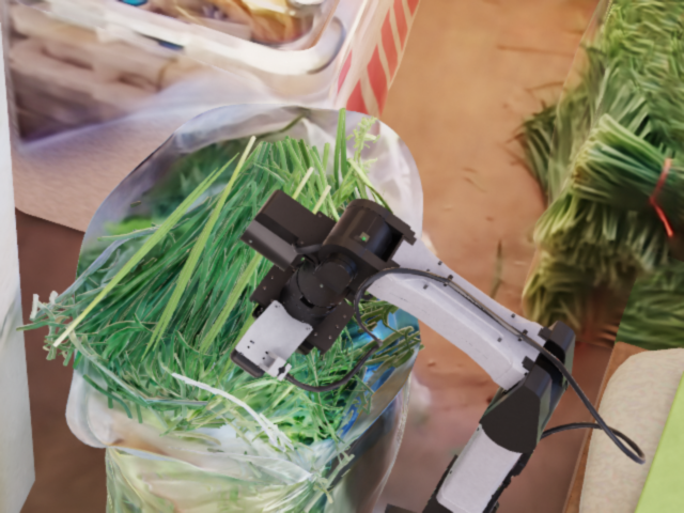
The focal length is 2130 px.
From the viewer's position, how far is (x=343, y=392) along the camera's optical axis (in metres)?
2.514

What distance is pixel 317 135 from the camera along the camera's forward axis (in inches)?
108.21

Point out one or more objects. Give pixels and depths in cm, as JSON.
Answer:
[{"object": "long light-green leaf", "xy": [228, 307], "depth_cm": 246.2}]

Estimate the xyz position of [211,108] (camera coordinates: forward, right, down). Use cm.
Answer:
(283.9, -17.5, -19.8)

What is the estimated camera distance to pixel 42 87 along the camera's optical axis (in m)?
2.924

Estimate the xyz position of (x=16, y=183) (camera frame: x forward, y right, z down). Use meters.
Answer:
(3.131, -0.479, -0.108)

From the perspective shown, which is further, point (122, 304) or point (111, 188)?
point (111, 188)

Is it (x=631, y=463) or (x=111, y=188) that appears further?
(x=111, y=188)

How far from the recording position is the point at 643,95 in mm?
2979

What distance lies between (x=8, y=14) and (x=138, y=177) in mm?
344

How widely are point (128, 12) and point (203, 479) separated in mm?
659

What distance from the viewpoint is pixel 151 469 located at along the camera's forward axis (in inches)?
96.20

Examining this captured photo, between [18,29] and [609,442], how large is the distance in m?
0.957

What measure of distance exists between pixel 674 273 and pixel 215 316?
2.556 ft

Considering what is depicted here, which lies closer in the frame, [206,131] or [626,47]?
[206,131]

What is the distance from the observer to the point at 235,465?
2393 millimetres

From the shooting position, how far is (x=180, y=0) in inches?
111.13

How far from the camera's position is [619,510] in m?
2.605
